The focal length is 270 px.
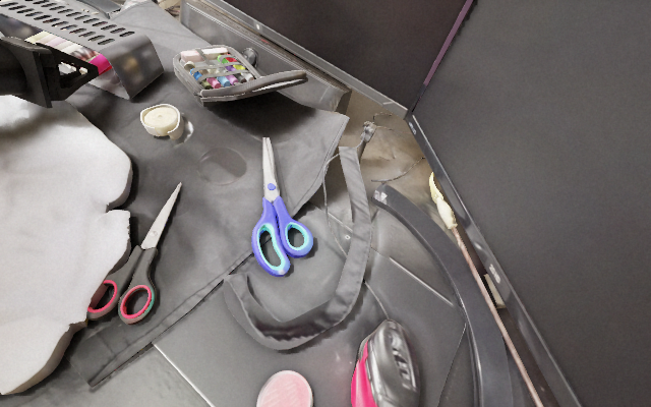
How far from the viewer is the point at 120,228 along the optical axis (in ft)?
1.047

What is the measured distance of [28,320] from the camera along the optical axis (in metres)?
0.253

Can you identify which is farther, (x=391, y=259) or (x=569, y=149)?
(x=391, y=259)

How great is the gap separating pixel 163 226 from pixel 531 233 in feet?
1.320

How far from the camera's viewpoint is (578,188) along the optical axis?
0.695 ft

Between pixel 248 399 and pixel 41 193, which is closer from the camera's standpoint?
pixel 248 399

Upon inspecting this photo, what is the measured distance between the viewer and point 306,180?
15.52 inches

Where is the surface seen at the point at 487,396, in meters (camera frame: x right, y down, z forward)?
(0.180, 0.214, 0.298)

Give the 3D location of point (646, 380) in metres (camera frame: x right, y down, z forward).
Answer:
(0.214, 0.118, 0.180)

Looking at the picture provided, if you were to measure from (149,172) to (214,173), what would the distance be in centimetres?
9.2

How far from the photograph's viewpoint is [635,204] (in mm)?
181

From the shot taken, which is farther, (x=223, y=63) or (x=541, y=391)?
(x=223, y=63)

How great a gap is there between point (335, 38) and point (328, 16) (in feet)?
0.096

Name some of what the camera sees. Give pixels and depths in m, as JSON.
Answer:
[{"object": "wand", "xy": [450, 221], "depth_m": 0.416}, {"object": "blue scissors", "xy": [271, 189], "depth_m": 0.377}, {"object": "dark grey fabric bag", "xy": [184, 276], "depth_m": 0.312}, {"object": "cream roll", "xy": [163, 123], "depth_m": 0.391}, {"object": "black sewing kit case", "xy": [185, 78], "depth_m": 0.447}]

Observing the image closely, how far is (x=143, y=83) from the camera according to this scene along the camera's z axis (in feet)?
1.434

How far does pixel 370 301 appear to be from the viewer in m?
0.343

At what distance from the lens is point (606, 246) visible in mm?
196

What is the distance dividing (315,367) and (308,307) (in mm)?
63
